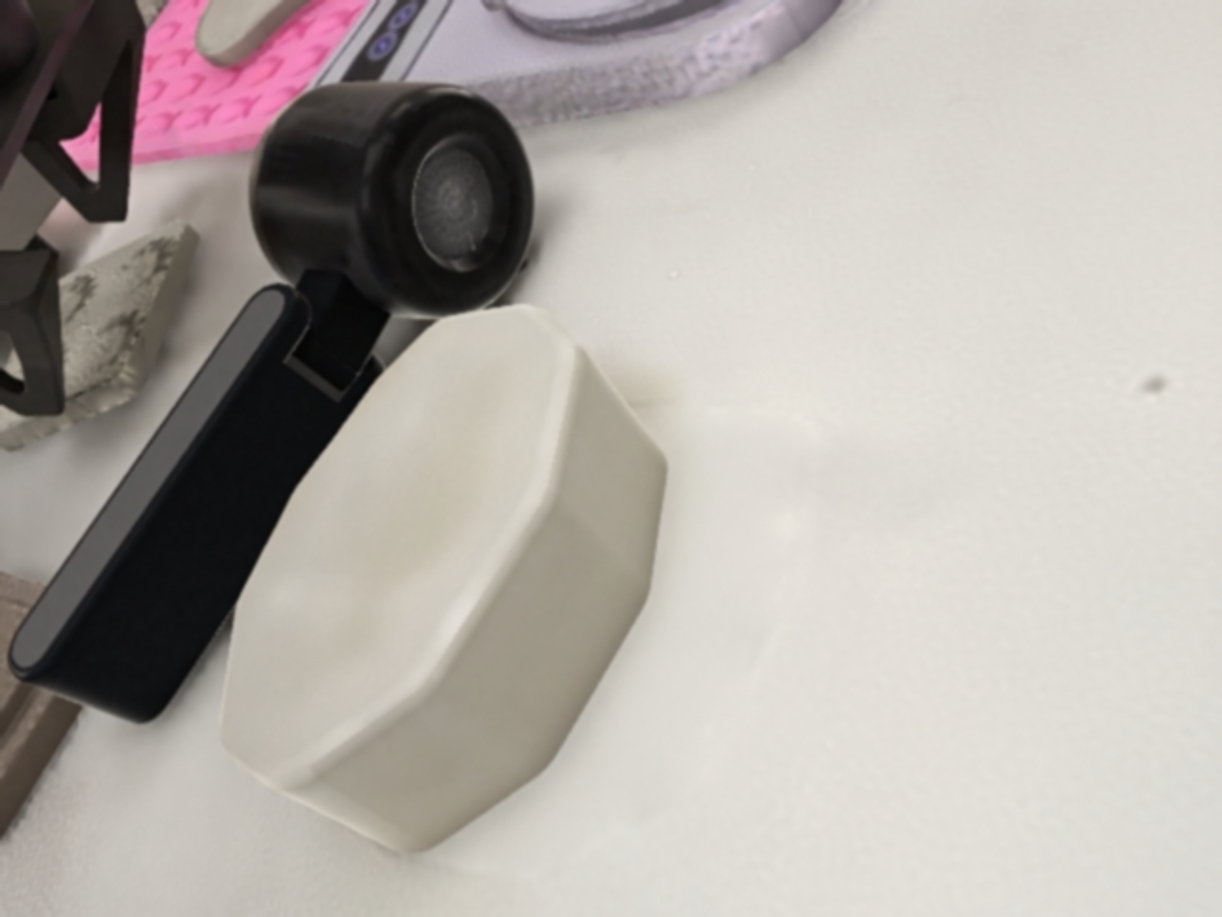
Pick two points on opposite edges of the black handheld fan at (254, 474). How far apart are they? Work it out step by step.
Physical span ≈ 17.2 cm
Endpoints: (131, 723), (449, 84)
Span in pixels = √((449 - 131)² + (723 - 84)²) = 714 px
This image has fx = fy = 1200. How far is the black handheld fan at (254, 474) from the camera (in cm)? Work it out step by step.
Distance from the camera = focal length × physical span / span in pixels = 1200 × 17.2 / 714 = 28.9 cm
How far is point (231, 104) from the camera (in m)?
0.479
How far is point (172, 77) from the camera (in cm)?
53.2
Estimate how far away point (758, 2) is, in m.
0.308
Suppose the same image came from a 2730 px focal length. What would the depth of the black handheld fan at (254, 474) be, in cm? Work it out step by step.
Distance from the camera = focal length × physical span / span in pixels = 2730 × 17.2 / 714 = 65.8 cm
